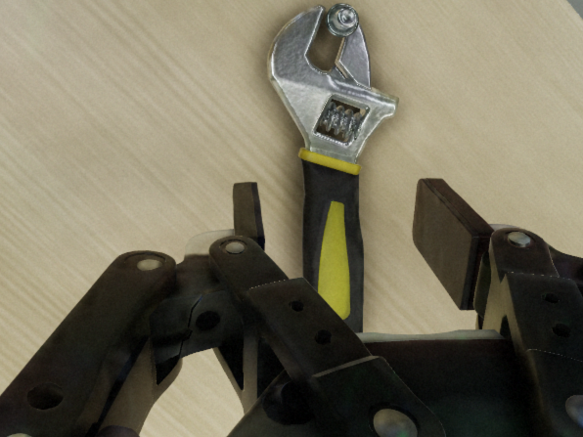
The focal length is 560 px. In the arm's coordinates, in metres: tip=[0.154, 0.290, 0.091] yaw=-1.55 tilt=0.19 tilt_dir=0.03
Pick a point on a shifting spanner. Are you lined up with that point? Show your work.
Shifting spanner: pixel (320, 157)
Where the gripper would land: (298, 162)
Gap right in the picture: about 0.007 m
Gap up in the picture: about 0.004 m
Picture right, in the arm's axes = (cos(yaw), sin(yaw)) = (cos(-1.55), sin(-1.55)) = (0.021, -1.000)
Picture up, in the arm's axes = (-sin(yaw), cos(yaw)) = (1.000, 0.021)
Move = gap right * picture right + gap up * picture up = 0.007 * (0.021, -1.000) + 0.004 * (1.000, 0.021) = (0.004, -0.007) m
Goal = tip + move = (0.154, 0.290) + (0.004, -0.007) = (0.158, 0.283) m
Length of the move = sqrt(0.004^2 + (-0.007)^2) = 0.008 m
Lined up (within 0.02 m)? 0.008 < 0.02, so yes
